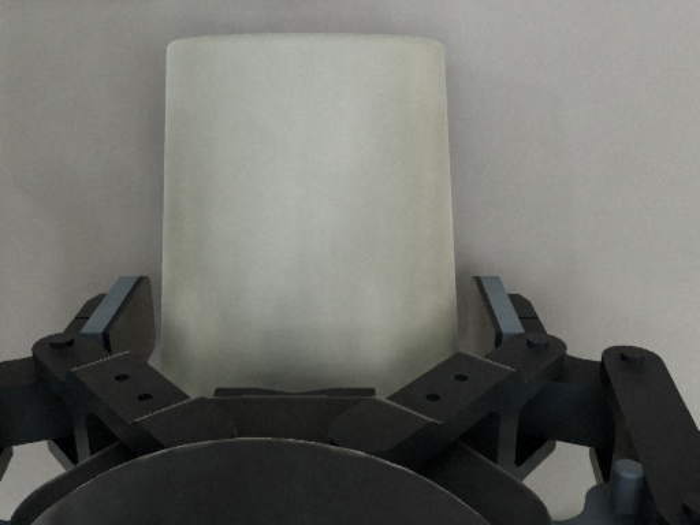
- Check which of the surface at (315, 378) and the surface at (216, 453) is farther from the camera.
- The surface at (315, 378)
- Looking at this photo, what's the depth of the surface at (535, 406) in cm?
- 16 centimetres
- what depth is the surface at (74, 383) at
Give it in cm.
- 15 centimetres
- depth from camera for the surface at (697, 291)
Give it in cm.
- 24 centimetres
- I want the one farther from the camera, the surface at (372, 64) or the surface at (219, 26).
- The surface at (219, 26)
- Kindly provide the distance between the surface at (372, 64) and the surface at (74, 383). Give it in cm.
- 8 centimetres
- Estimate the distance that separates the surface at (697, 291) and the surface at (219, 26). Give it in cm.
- 16 centimetres
